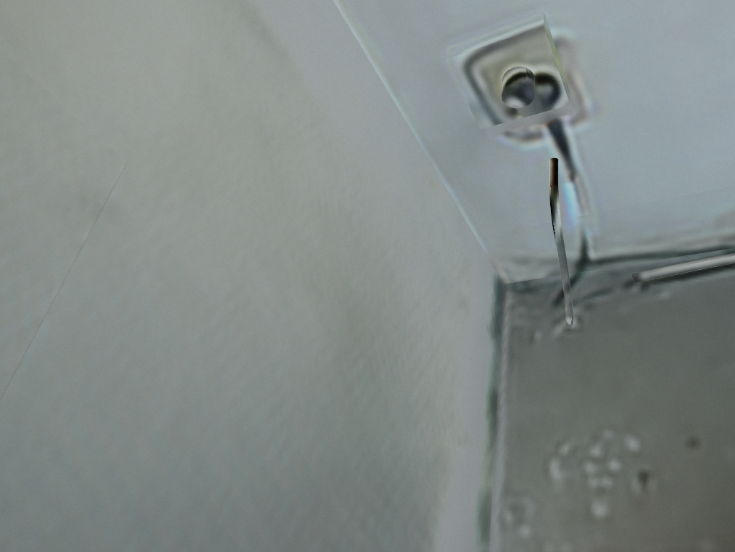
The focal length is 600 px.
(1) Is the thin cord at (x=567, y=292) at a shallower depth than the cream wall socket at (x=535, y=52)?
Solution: No.
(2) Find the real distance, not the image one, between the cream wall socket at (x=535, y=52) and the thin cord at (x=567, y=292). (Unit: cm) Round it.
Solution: That's roughly 26 cm.
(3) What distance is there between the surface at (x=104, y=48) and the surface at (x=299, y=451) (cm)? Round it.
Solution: roughly 24 cm
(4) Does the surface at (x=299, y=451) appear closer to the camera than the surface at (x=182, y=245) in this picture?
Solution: No.
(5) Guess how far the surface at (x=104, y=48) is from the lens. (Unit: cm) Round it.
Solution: Its depth is about 28 cm.
